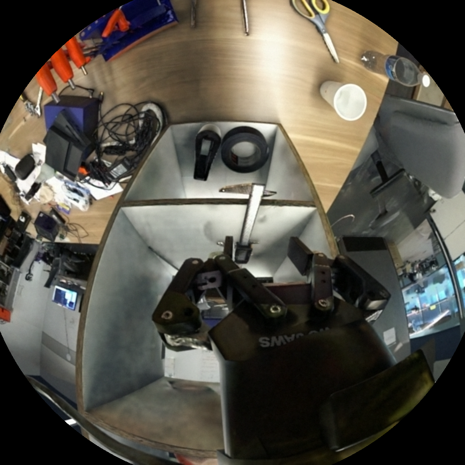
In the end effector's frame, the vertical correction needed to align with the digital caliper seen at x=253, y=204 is 0.9 in up.
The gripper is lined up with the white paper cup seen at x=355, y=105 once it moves 10.5 in right and 9.8 in up.
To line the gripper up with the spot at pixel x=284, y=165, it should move 3.9 in right and 2.9 in up.
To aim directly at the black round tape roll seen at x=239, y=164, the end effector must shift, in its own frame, up.
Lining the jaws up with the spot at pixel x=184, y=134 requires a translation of 5.9 in left and 6.3 in up.
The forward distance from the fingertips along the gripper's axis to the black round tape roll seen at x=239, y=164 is 13.4 in.
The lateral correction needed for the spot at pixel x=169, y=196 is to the left.
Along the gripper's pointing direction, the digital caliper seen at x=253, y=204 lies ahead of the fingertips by 2.4 in.
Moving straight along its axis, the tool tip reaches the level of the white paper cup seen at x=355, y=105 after 7.7 in.
